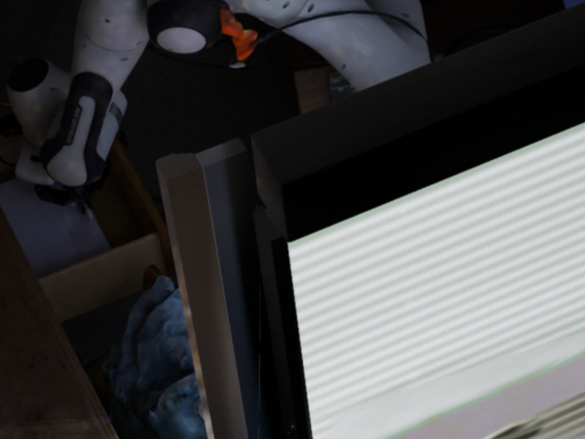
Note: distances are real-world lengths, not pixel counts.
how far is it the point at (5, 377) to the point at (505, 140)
154 cm
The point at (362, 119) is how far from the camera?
240 cm
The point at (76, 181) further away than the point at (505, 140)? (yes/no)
Yes
